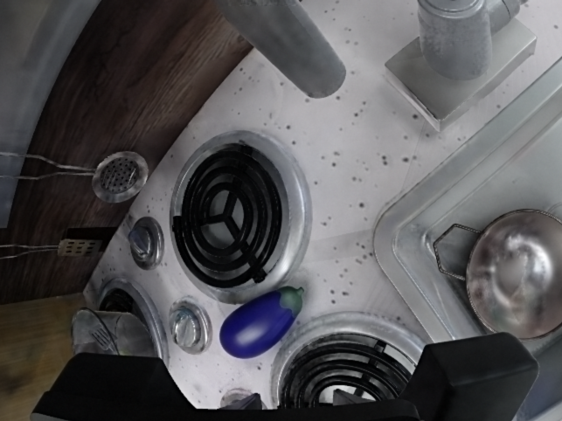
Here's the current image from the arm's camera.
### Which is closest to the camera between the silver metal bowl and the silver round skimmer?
the silver metal bowl

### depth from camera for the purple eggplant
about 20.4 cm

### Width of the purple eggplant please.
about 3.3 cm

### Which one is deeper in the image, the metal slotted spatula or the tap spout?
the metal slotted spatula

